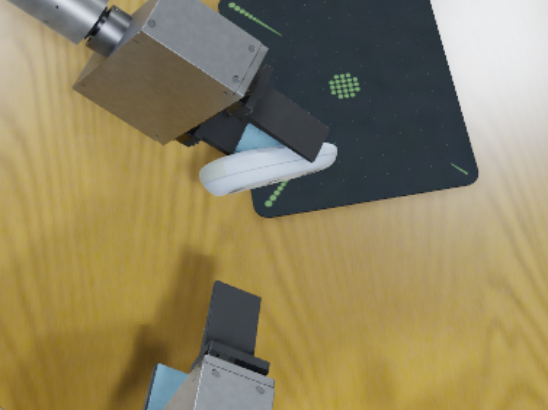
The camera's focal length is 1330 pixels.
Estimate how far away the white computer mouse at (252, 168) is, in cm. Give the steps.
Real size ≈ 10.3 cm
Opposite edges: (201, 181), (335, 148)
Size in pixels = √((335 - 201)² + (181 - 148)²) = 138 px
Depth = focal length × real size / size in pixels = 1330 × 10.3 / 138 = 99.3 cm
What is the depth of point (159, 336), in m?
1.091
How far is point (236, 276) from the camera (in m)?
1.127
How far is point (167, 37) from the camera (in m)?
0.891
